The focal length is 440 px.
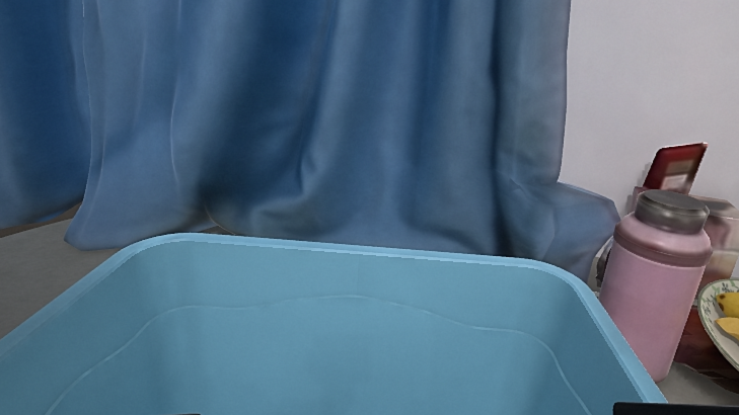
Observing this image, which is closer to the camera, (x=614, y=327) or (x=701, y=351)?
(x=614, y=327)

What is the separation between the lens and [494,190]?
57.7 centimetres

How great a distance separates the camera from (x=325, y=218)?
614 mm

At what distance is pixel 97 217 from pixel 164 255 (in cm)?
39.3

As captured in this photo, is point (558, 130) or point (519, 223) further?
point (519, 223)

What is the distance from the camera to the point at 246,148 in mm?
608

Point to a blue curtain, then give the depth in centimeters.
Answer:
(102, 52), 62.3 centimeters

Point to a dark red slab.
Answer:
(680,175)

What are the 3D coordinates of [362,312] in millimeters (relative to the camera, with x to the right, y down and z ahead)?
(-4, 74, 321)

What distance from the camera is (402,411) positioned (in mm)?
343

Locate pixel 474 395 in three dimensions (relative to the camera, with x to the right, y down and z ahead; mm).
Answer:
(80, 140, 333)

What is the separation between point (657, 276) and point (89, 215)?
691 mm

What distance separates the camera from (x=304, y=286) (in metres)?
0.320

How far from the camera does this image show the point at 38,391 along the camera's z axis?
0.748 ft

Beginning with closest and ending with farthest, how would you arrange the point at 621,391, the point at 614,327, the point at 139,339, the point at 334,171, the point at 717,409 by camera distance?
the point at 717,409 < the point at 621,391 < the point at 614,327 < the point at 139,339 < the point at 334,171

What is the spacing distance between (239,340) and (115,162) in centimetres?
42.4

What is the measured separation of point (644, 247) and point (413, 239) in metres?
0.330

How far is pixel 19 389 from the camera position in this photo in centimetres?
21.8

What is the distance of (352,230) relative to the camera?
2.168ft
